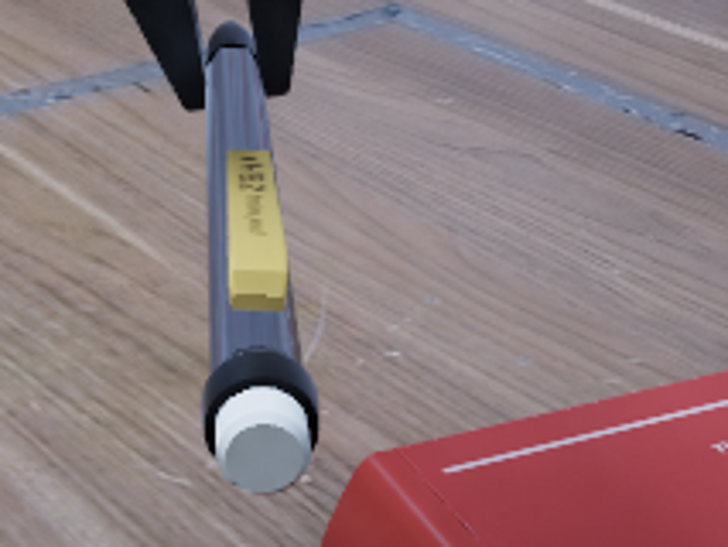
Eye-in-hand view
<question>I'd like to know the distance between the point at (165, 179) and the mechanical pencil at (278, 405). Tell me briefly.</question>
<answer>~46.7 cm</answer>
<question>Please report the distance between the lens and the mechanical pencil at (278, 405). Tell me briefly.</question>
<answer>12.4 cm.</answer>
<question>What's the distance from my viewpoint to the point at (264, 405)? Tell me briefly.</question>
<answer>It's about 12.4 cm away.</answer>
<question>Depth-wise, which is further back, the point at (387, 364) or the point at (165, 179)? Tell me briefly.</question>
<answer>The point at (165, 179) is the more distant one.</answer>
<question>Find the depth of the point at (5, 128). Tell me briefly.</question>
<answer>Close to 62.0 cm.</answer>
